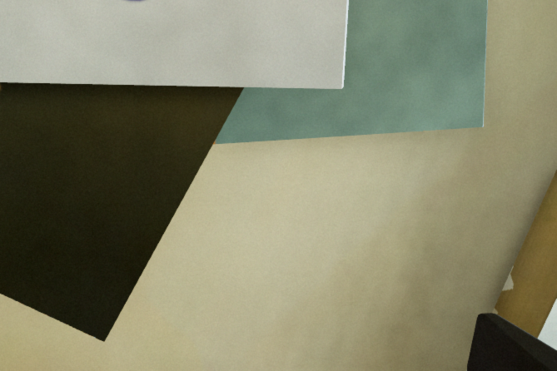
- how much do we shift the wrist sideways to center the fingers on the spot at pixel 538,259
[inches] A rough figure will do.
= right by 4
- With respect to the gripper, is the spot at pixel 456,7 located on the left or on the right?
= right
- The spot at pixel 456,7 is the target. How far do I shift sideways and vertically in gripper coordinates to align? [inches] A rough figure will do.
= right by 2 / up by 2
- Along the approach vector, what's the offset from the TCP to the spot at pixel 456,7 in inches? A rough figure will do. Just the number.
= 2
